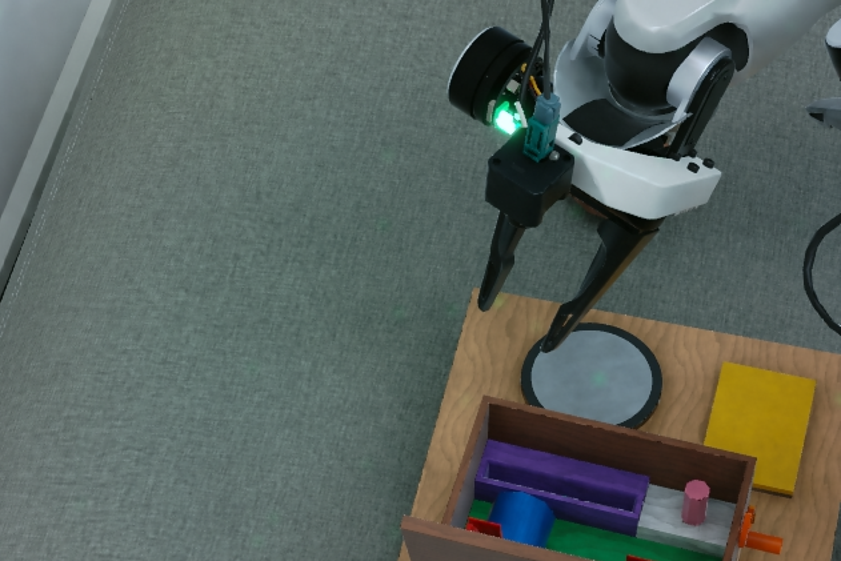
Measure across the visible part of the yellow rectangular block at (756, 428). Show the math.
Real size: about 4.8 cm
Opposite edges: (709, 419), (804, 439)
Apparent size = sqrt((804 - 709)^2 + (439 - 419)^2) = 97 px
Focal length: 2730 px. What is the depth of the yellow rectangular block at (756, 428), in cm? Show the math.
Distance from the camera = focal length * real size / apparent size = 2730 * 4.8 / 97 = 135.1 cm
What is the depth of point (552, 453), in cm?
131.5
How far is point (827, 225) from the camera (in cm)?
107.8
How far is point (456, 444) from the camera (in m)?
1.377
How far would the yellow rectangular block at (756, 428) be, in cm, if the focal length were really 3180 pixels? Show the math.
Distance from the camera = focal length * real size / apparent size = 3180 * 4.8 / 97 = 157.4 cm
